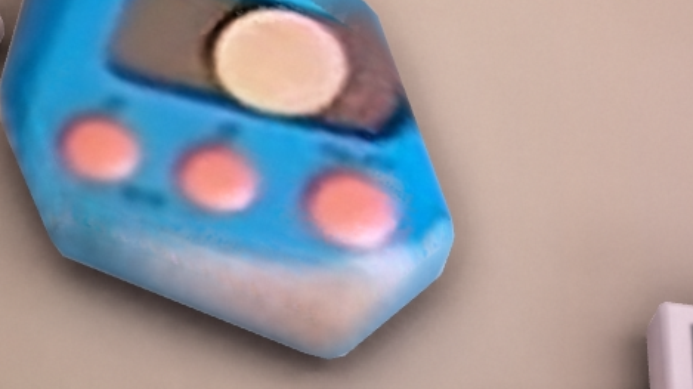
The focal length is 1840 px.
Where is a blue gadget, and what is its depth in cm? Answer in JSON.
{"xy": [256, 182], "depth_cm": 26.8}
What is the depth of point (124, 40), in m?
0.283
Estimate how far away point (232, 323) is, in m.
0.268
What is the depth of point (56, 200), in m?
0.267
